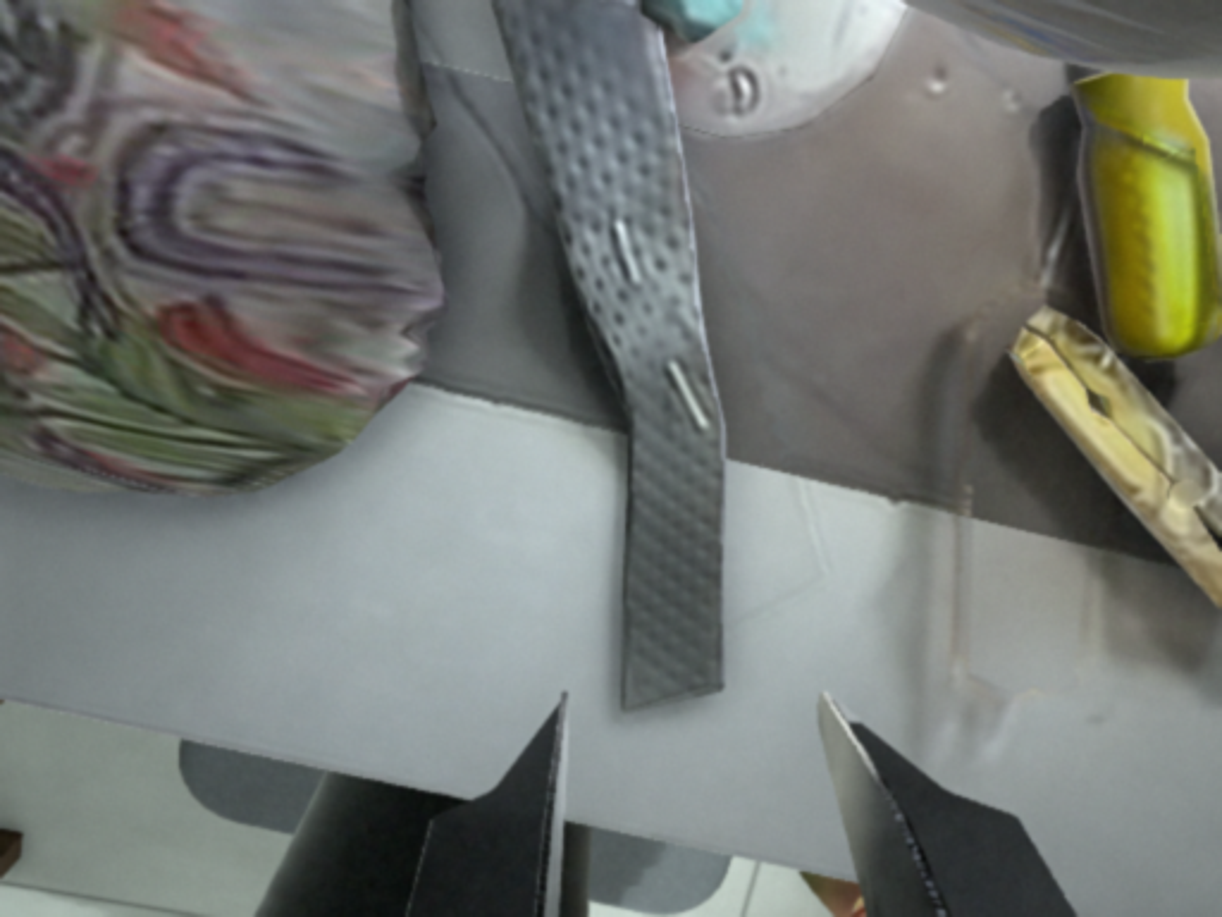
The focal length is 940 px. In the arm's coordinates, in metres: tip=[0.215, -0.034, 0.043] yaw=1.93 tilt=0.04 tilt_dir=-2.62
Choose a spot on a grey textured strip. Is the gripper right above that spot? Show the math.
Grey textured strip: pixel (676, 555)
Spot straight below the gripper: (671, 555)
Error right in the image ≈ 0.001 m
Error up in the image ≈ 0.000 m
Image right, in the arm's axes = (cos(yaw), sin(yaw)) = (cos(1.93), sin(1.93)) = (-0.352, 0.936)
Image up, in the arm's axes = (-sin(yaw), cos(yaw)) = (-0.936, -0.352)
Move = error right × image right + error up × image up = 0.001 × (-0.352, 0.936) + 0.000 × (-0.936, -0.352) = (0.000, 0.001) m
Target = tip + move = (0.215, -0.034) + (0.000, 0.001) = (0.215, -0.033) m
Distance to move = √(0.000² + 0.001²) = 0.001 m
Lined up (within 0.02 m)? 0.001 < 0.02, so yes
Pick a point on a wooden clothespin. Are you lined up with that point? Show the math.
Wooden clothespin: pixel (1127, 440)
Spot straight below the gripper: (671, 555)
Error right in the image ≈ 0.079 m
Error up in the image ≈ 0.025 m
Image right, in the arm's axes = (cos(yaw), sin(yaw)) = (cos(1.93), sin(1.93)) = (-0.352, 0.936)
Image up, in the arm's axes = (-sin(yaw), cos(yaw)) = (-0.936, -0.352)
Move = error right × image right + error up × image up = 0.079 × (-0.352, 0.936) + 0.025 × (-0.936, -0.352) = (-0.051, 0.065) m
Target = tip + move = (0.215, -0.034) + (-0.051, 0.065) = (0.164, 0.031) m
Distance to move = √((-0.051)² + 0.065²) = 0.083 m
Lined up (within 0.02 m)? 0.083 ≥ 0.02, so no
